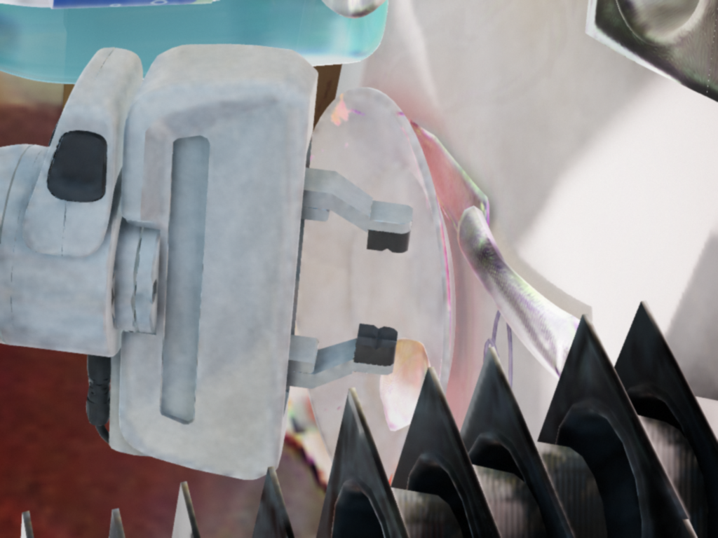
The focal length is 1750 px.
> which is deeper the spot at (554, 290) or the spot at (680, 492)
the spot at (554, 290)
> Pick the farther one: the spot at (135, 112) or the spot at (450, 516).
the spot at (135, 112)
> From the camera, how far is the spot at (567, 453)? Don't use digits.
fifty-nine centimetres
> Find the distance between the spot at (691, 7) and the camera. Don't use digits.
fifty-nine centimetres
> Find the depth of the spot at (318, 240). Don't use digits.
one hundred two centimetres
